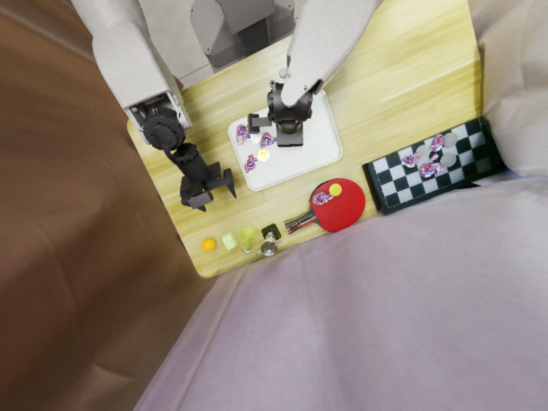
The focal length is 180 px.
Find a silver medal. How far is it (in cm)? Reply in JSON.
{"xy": [419, 151], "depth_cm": 51.3}
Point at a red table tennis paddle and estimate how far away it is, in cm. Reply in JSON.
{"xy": [338, 220], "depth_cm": 59.2}
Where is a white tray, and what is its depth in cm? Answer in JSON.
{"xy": [311, 155], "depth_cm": 57.4}
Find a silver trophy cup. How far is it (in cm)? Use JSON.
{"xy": [270, 236], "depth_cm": 57.4}
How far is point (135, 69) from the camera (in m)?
0.301
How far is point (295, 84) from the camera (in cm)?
27.5
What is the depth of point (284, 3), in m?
0.816
